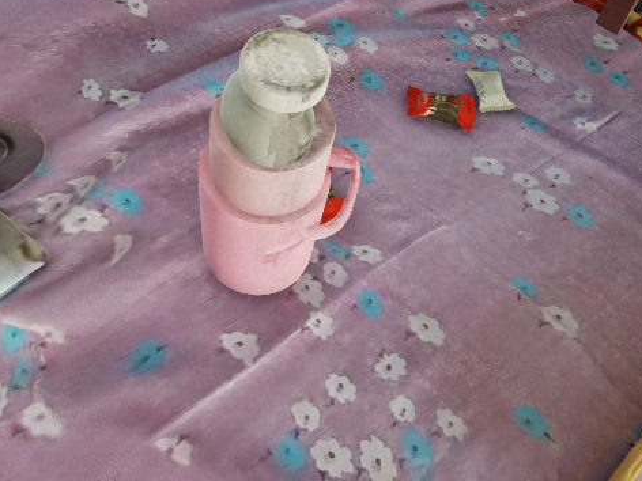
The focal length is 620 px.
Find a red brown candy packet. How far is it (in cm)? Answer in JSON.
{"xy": [448, 110], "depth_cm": 54.5}
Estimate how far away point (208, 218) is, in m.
0.378
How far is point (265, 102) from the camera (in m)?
0.297
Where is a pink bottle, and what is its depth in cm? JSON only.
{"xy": [255, 162], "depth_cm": 32.1}
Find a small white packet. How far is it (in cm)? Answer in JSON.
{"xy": [482, 82], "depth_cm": 57.2}
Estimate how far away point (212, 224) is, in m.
0.378
